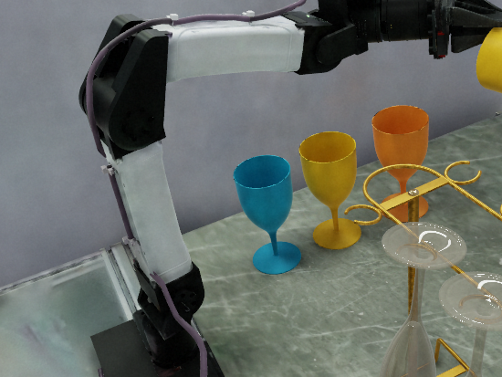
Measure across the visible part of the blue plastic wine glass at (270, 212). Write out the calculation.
Real size ≈ 18.3 cm
Endpoints: (258, 156), (284, 272)
Size in the image = √((284 − 258)² + (272 − 156)²) = 119 px
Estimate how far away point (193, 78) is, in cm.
119.0
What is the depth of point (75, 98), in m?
1.140
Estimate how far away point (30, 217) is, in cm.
122.6
